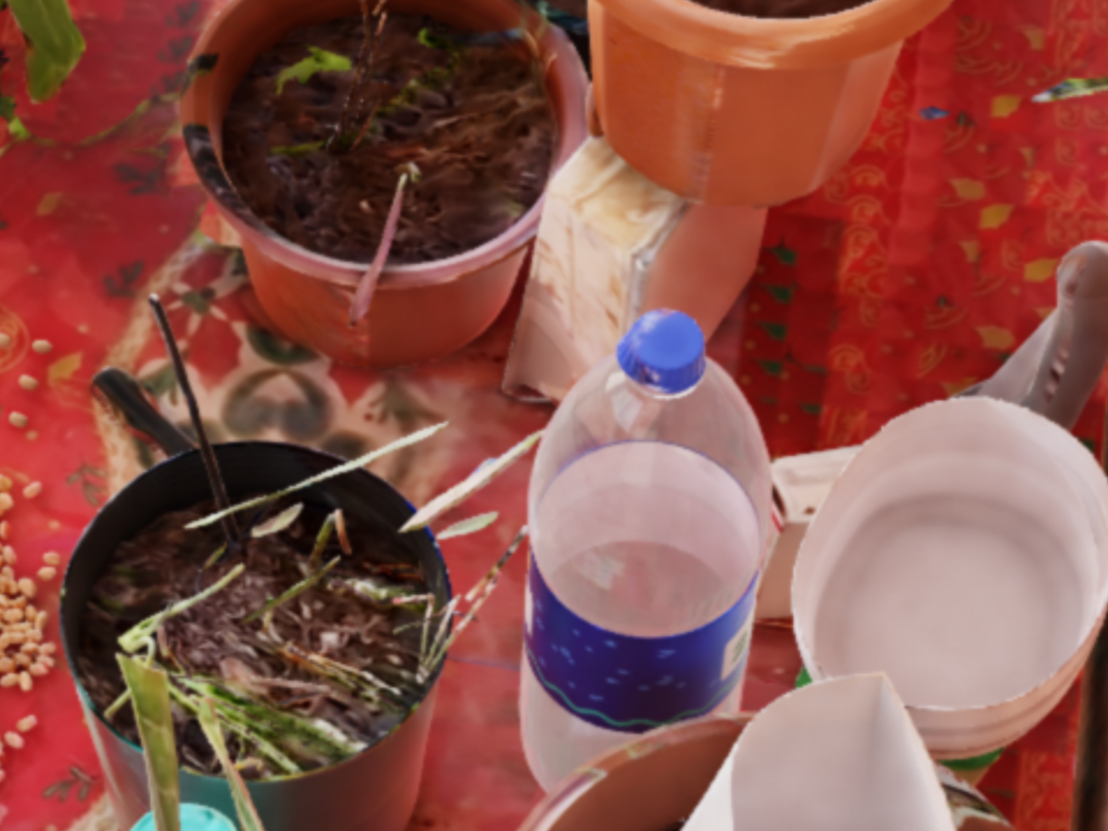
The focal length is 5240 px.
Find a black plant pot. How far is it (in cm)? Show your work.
Position in the image: (278, 672)
Edges: (60, 611), (427, 738)
Apparent size = sqrt((427 - 60)^2 + (738 - 611)^2) = 388 px
True size: about 16.3 cm
Depth = focal length * true size / apparent size = 5240 * 16.3 / 388 = 220.1 cm
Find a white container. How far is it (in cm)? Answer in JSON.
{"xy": [840, 748], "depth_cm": 211.0}
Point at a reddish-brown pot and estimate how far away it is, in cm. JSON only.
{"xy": [299, 297], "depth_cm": 236.6}
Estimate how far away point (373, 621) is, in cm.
221.8
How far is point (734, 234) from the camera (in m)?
2.367
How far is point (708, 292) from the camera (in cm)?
237.7
